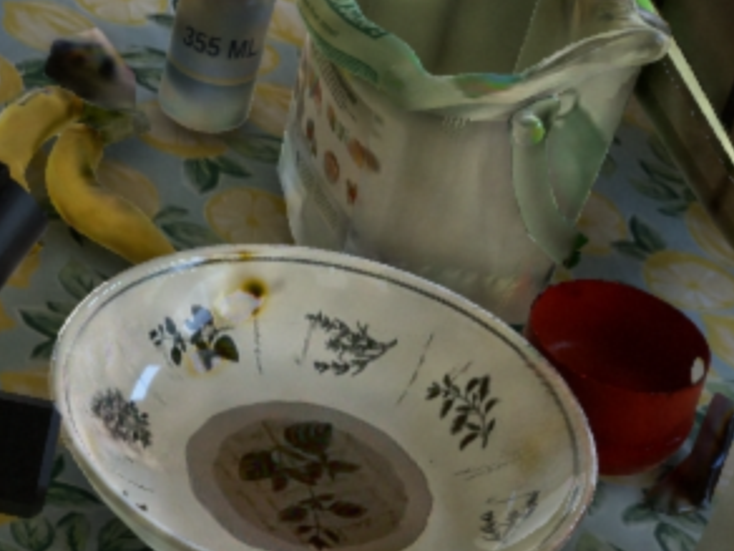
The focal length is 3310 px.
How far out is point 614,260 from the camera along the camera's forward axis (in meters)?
2.292

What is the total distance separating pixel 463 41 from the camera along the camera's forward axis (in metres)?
2.247

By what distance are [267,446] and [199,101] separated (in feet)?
1.168

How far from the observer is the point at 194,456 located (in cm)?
199.3

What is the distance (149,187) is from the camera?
2241mm

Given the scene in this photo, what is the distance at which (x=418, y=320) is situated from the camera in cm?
208.5

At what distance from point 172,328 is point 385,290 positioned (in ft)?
0.463

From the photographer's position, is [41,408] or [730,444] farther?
[730,444]

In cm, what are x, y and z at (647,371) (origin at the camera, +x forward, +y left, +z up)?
(215.4, -18.2, -6.2)

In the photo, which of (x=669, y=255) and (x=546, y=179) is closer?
(x=546, y=179)

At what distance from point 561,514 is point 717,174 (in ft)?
0.916

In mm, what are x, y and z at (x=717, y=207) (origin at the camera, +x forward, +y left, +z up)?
(2115, -224, 43)

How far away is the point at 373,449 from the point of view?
2.038 metres

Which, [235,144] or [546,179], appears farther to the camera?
[235,144]

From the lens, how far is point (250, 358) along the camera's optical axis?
2.068m

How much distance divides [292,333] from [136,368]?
11.5 centimetres

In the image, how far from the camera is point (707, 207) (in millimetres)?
2129
